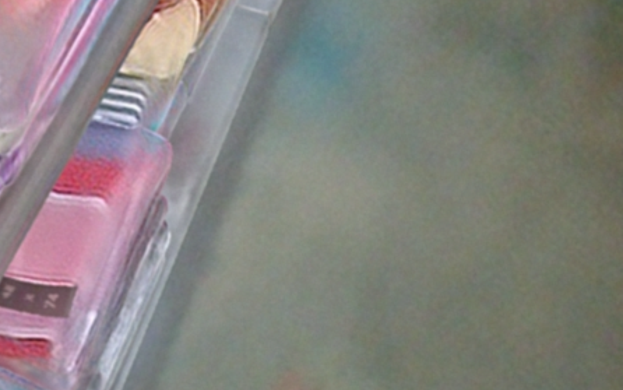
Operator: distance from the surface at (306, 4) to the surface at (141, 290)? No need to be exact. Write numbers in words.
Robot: three feet
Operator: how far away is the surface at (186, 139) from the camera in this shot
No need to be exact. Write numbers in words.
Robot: five feet
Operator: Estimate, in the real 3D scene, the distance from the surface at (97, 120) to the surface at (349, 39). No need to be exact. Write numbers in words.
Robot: two feet
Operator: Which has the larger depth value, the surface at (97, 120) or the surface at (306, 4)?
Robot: the surface at (306, 4)
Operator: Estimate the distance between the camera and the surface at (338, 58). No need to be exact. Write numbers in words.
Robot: six feet
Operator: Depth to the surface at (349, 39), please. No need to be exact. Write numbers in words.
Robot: six feet
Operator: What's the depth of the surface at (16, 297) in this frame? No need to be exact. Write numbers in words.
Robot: three feet
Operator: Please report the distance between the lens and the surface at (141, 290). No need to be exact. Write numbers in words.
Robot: four feet
